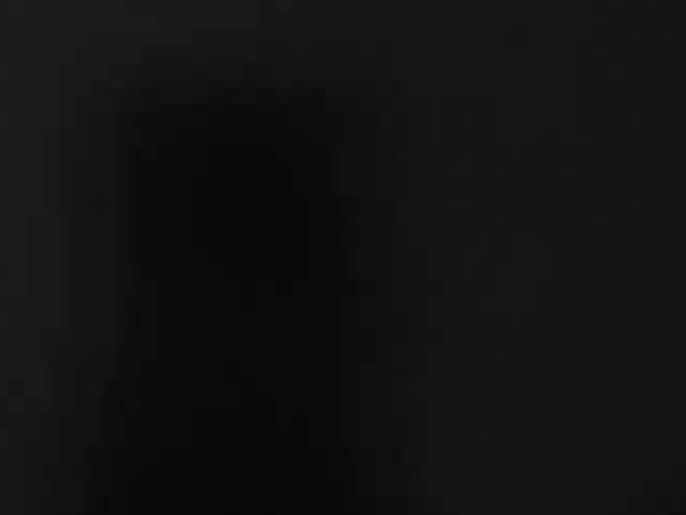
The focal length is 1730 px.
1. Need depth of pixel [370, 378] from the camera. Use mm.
Around 106mm.
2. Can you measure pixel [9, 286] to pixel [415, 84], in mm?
It's about 28mm.
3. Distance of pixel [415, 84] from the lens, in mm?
Approximately 107mm.
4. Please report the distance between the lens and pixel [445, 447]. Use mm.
Looks like 106mm.
